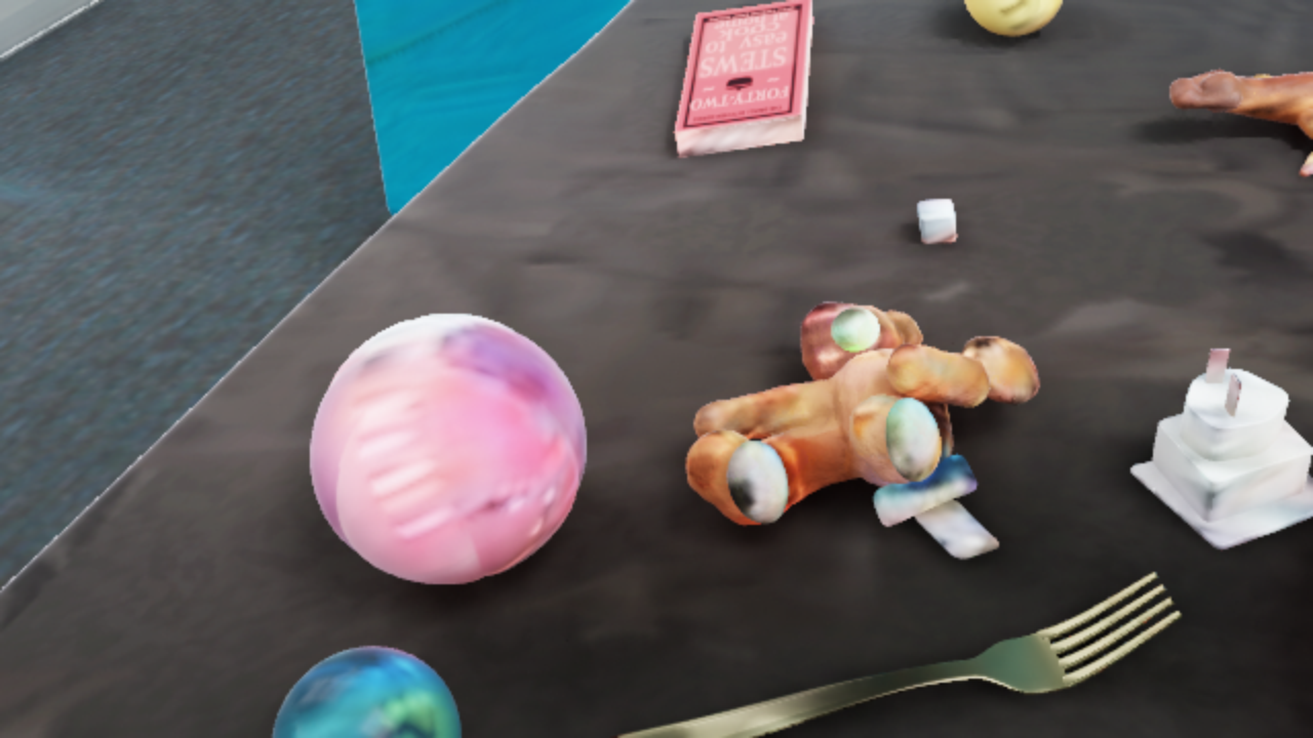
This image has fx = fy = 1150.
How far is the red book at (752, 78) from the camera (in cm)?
76.4
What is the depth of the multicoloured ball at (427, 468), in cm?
43.8
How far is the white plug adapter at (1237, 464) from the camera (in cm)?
42.9
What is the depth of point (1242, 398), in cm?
43.1
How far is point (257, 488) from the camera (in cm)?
54.8
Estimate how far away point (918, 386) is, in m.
0.45
